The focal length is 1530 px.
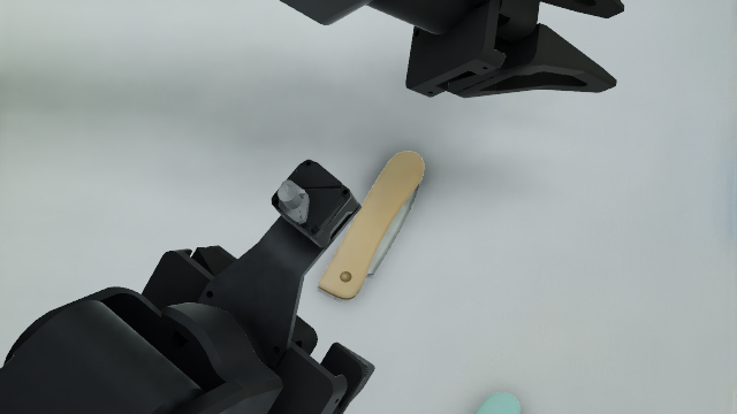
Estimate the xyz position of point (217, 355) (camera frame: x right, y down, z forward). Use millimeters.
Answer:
(-61, 60, 611)

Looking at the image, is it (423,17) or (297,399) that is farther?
(423,17)

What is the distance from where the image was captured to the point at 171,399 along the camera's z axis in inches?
22.45

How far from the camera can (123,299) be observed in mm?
626

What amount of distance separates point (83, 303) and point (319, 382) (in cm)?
10.9

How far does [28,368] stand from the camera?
1.882 feet

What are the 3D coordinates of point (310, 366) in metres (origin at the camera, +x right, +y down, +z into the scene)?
(-0.025, 0.067, 0.647)

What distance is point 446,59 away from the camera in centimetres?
73.1

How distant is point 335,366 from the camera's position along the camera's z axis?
67.4 centimetres

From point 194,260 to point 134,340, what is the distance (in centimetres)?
9.3

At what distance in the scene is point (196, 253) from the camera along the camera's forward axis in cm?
69.1

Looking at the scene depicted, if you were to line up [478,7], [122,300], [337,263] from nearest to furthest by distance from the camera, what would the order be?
[122,300] → [478,7] → [337,263]

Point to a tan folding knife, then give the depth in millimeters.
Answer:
(390, 215), 873 millimeters

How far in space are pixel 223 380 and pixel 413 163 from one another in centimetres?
30.7

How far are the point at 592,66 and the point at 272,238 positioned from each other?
0.206 m

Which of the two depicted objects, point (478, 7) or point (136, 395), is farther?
point (478, 7)

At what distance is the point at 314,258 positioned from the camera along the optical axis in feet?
2.113

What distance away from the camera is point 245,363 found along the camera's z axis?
0.623 meters
